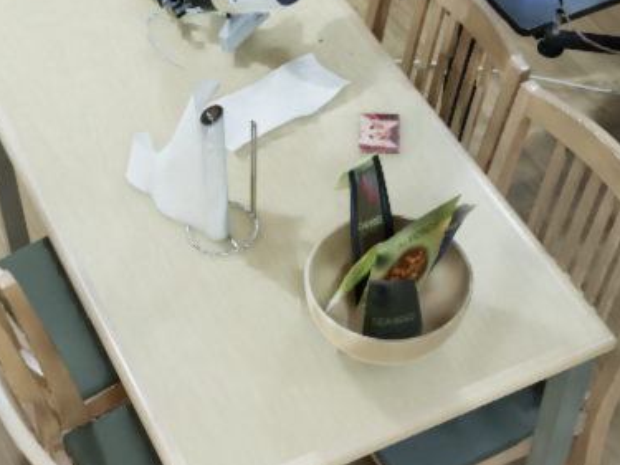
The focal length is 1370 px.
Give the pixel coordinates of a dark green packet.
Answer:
(389, 321)

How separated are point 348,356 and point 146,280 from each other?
37.0cm

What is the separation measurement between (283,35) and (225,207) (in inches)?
21.50

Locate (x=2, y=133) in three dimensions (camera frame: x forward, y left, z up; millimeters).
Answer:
(2528, 568, 183)

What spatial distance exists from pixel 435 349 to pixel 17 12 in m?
1.179

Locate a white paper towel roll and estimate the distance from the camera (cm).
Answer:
(195, 197), 231.7 cm

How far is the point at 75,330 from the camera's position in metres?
2.638

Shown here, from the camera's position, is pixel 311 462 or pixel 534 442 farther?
pixel 534 442

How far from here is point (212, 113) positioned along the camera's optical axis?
217.9 cm

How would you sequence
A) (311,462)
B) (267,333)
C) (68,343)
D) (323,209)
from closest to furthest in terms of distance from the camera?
(311,462), (267,333), (323,209), (68,343)

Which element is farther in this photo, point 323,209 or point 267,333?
point 323,209

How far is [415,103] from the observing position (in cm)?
258.7

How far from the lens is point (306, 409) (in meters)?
2.129

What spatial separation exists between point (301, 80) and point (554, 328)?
72.2 centimetres

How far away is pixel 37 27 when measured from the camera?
2718 mm

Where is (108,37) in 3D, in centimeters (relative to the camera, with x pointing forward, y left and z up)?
(270.1, 39.7, 38.4)

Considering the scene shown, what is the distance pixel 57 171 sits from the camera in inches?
96.85

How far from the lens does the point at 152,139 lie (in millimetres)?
2515

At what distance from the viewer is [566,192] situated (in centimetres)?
250.0
